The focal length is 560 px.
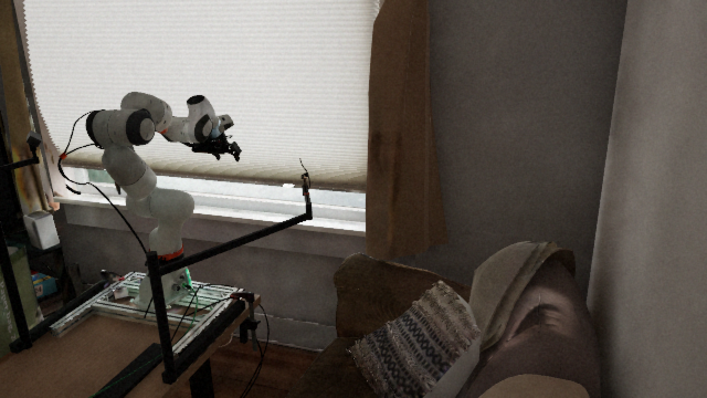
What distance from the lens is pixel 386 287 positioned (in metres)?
2.220

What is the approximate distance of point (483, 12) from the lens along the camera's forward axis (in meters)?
2.193

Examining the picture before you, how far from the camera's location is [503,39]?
7.224ft

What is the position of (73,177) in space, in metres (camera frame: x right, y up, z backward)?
(-1.518, 0.117, -3.045)

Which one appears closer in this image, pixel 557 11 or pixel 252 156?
pixel 557 11

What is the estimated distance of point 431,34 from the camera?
7.485 ft

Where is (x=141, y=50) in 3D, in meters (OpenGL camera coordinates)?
(-0.961, 0.675, -2.552)

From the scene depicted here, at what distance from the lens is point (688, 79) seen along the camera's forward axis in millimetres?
1111

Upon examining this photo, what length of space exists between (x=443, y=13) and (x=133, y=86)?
4.779 feet

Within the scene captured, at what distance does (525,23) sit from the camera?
7.083 feet

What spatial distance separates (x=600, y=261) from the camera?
2.123 meters

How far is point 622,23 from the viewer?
2.057m

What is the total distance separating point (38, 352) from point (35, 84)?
5.027 ft

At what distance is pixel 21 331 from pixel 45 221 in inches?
46.76

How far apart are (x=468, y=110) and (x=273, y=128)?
0.853m

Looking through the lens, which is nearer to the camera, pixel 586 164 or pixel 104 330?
pixel 104 330

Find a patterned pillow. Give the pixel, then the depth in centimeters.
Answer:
[386, 357], 197.4 centimeters

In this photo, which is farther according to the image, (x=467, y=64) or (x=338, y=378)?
(x=467, y=64)

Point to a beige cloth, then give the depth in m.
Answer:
[485, 301], 1.865 m
